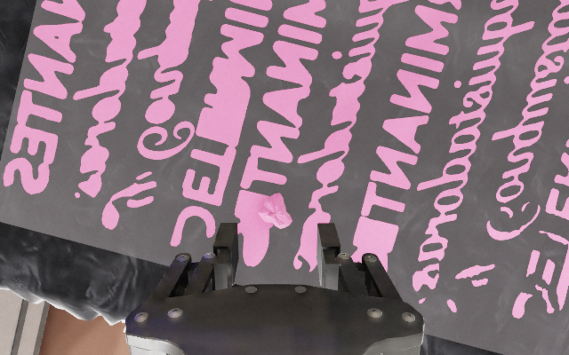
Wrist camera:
How do I get my jaws over to the crumpled pink scrap at pixel <279, 215>? Need all three directions. right: 0 in, then up: 0 in, then forward: 1 in
Before grasping point <355, 51>, what lateral and vertical alignment move is needed? right: 1 in, then up: 3 in
Work out how far left or right point <104, 275> is from the claw. left: 3 in
Would point <299, 123> remain out ahead of the end effector after it moves 3 in forward? Write 1 for yes and 0 for no. 0
